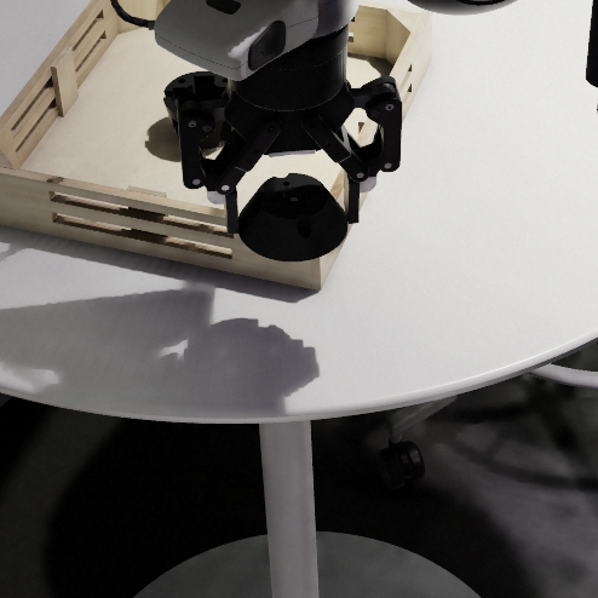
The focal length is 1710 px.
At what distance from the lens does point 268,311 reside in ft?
4.023

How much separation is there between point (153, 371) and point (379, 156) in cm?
22.4

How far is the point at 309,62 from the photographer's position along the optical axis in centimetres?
101.4

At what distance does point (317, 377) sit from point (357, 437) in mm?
1411

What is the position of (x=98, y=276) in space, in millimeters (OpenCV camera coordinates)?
(-147, -16, 1260)

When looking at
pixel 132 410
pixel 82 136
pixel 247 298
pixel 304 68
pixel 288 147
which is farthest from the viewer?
pixel 82 136

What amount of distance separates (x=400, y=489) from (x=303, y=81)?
1.539 meters

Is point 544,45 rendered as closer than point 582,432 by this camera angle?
Yes

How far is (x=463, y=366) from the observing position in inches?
46.46

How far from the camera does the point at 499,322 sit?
3.971 feet

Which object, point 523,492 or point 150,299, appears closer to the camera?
point 150,299

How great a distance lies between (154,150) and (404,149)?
20.0 centimetres

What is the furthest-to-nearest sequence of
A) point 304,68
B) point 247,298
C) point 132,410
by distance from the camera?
point 247,298, point 132,410, point 304,68

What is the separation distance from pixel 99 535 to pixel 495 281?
133.4 centimetres

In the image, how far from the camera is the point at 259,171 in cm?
134.1

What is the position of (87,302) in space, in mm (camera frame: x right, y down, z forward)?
(-153, 2, 1240)

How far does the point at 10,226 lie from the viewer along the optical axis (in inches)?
51.34

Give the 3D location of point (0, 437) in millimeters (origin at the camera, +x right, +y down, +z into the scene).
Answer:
(-451, 209, 2601)

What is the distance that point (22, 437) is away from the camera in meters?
2.600

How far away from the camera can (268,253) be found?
1.121 m

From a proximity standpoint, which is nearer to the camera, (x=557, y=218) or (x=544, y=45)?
(x=557, y=218)

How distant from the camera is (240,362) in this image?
3.903 feet

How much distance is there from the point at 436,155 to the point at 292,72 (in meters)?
0.353
